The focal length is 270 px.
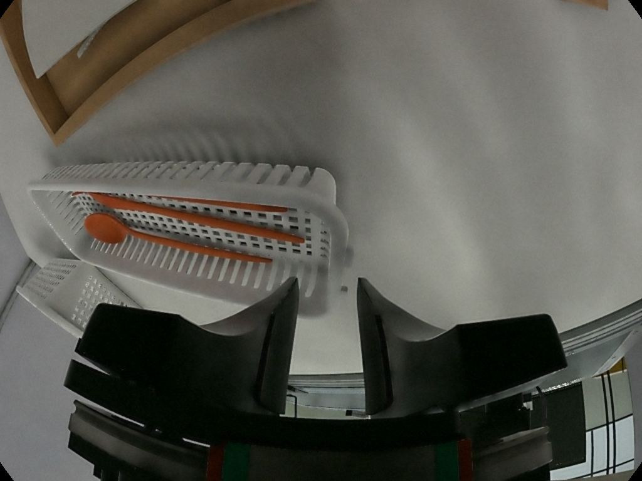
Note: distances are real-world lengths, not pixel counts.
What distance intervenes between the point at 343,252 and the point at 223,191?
0.182ft

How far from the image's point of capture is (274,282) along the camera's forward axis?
0.184 m

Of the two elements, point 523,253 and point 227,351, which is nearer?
point 227,351

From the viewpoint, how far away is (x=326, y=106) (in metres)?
0.106

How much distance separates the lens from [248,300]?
17.6cm

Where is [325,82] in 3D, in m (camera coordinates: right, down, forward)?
(0.002, -0.065, 0.098)

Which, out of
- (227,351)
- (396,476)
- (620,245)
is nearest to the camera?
(396,476)

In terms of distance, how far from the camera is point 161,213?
0.166 meters

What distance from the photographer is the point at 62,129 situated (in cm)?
9.7

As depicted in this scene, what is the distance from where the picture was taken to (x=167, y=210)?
0.539ft

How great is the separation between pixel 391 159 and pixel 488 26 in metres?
0.076

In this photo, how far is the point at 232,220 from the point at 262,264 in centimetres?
5.3

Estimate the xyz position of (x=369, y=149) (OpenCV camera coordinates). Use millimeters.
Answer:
(23, -42, 119)

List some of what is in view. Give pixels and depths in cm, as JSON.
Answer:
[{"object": "wooden tray", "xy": [195, 32], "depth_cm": 6.4}, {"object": "orange spoon", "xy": [115, 231], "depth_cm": 19.9}, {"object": "small white tray", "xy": [315, 196], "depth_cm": 9.7}, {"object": "orange knife", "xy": [213, 222], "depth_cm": 16.3}]

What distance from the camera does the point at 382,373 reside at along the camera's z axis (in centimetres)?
8.3

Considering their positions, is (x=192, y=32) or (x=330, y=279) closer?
(x=192, y=32)

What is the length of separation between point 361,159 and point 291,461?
12.1 centimetres

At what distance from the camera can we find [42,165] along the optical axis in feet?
0.516
